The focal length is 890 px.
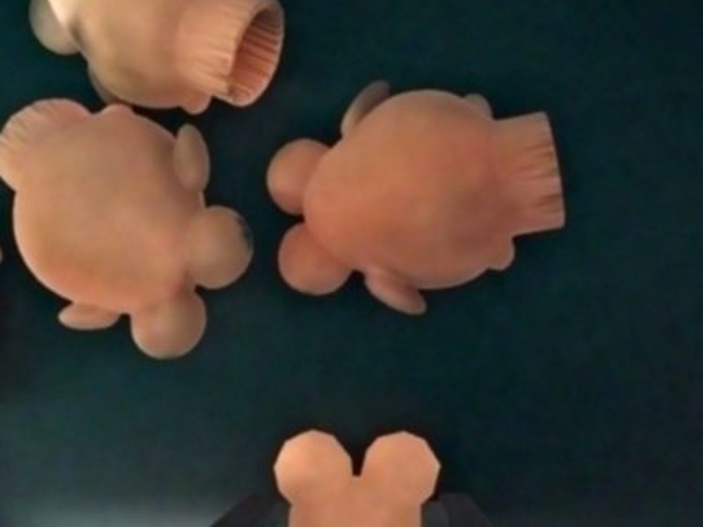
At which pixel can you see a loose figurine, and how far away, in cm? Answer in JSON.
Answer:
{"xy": [98, 2], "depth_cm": 13.3}

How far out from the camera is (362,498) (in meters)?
0.130

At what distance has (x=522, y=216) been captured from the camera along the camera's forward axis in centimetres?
13.0

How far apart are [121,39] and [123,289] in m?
0.037

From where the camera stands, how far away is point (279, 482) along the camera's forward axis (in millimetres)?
132

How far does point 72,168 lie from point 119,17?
0.023 metres

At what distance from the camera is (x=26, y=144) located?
0.139 meters

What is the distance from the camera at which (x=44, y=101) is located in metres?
0.144

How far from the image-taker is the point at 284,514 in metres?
0.127

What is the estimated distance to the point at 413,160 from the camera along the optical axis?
0.126 meters

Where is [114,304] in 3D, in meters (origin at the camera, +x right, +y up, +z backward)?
(-0.035, -0.006, -0.134)

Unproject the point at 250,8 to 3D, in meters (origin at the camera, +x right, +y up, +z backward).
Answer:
(-0.015, 0.037, -0.131)

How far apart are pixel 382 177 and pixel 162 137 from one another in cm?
3.4

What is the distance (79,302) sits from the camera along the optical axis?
138 millimetres

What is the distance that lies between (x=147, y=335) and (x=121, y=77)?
0.130 feet
